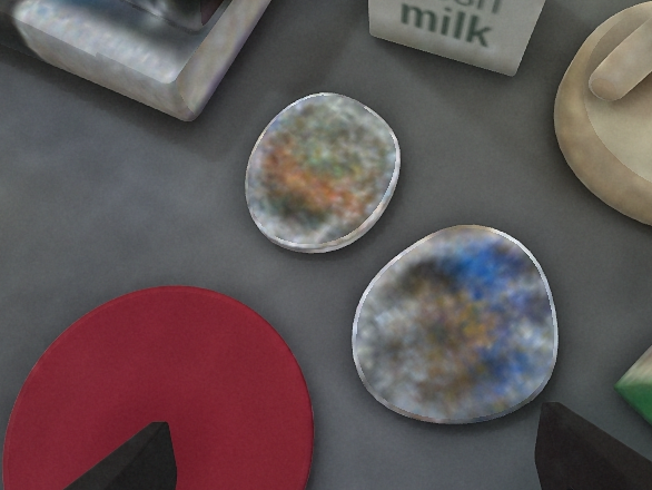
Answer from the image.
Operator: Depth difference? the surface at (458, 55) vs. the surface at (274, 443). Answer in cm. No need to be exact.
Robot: 3 centimetres.
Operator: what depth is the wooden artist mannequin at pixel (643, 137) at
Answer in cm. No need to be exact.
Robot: 17 centimetres.
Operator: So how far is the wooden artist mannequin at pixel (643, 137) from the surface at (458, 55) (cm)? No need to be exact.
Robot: 6 centimetres.
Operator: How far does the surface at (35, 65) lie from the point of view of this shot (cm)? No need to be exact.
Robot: 21 centimetres.
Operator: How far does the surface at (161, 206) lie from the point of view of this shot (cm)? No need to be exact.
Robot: 19 centimetres.
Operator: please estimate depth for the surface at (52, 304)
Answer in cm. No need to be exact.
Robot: 18 centimetres.
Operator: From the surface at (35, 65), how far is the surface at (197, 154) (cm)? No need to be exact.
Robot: 7 centimetres.
